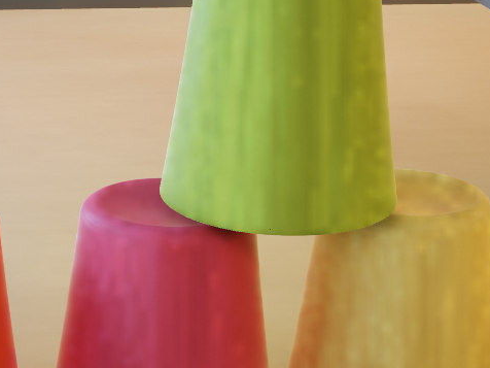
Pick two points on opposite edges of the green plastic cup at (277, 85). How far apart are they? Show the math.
Actual size: about 6.4 cm
Opposite edges: (179, 85), (387, 85)
Size in pixels = 387 - 179 = 208 px
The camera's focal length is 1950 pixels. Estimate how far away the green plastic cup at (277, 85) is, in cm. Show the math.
Distance from the camera = focal length * actual size / size in pixels = 1950 * 6.4 / 208 = 60.0 cm
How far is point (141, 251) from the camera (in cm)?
59.3
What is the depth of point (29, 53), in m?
1.105
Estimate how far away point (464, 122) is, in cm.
100.0
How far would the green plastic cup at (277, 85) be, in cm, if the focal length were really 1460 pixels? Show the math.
Distance from the camera = focal length * actual size / size in pixels = 1460 * 6.4 / 208 = 44.9 cm
